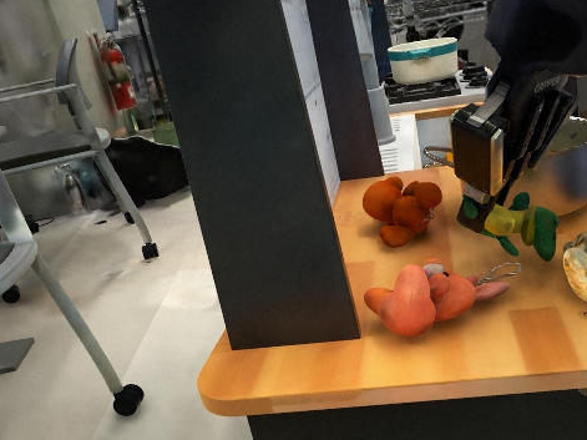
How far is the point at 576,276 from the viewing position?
346 millimetres

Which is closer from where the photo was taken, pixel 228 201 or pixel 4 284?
pixel 228 201

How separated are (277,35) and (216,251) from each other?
13.2 cm

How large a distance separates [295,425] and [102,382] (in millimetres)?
1232

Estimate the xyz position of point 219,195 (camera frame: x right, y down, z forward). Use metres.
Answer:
(-0.042, -0.014, 0.356)

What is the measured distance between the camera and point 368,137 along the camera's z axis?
0.671m

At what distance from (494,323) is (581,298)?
0.057 metres

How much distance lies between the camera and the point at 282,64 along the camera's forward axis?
0.322 meters

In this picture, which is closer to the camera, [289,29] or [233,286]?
[233,286]

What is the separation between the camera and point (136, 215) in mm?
2218

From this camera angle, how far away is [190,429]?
50.03 inches

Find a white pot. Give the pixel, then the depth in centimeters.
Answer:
(409, 69), 102.1 centimeters

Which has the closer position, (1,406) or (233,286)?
(233,286)

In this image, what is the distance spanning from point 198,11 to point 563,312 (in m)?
0.271

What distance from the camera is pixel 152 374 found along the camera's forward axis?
1.505 metres

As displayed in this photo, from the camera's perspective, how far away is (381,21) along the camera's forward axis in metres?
1.252

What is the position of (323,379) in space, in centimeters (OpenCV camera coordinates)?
(1.7, 9.1, 34.3)

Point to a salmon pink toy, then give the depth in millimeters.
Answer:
(414, 312), 343 millimeters

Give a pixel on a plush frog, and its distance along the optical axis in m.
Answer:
[541, 222], 0.395 m

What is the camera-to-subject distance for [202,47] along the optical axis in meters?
0.327

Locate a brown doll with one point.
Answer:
[401,216]
